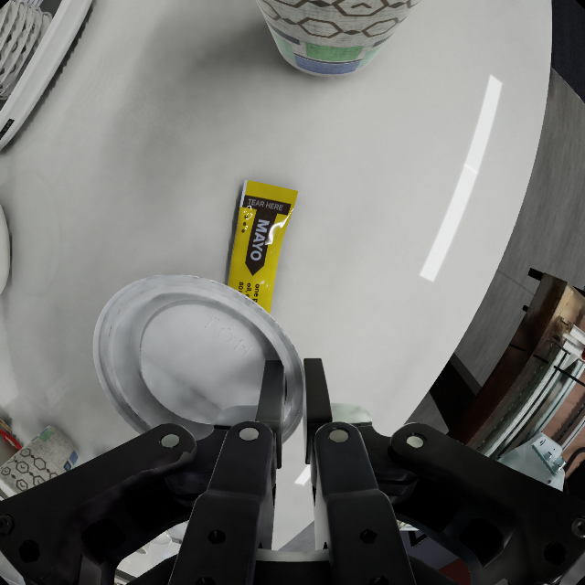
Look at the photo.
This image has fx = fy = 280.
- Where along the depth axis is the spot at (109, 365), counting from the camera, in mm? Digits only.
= 103
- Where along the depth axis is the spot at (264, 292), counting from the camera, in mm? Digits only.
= 162
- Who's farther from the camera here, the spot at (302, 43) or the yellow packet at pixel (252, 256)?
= yellow packet at pixel (252, 256)
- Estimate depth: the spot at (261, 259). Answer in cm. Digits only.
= 15.4
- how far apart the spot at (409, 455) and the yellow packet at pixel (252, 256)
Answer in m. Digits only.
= 0.126
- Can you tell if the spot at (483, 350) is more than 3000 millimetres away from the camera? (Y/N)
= N
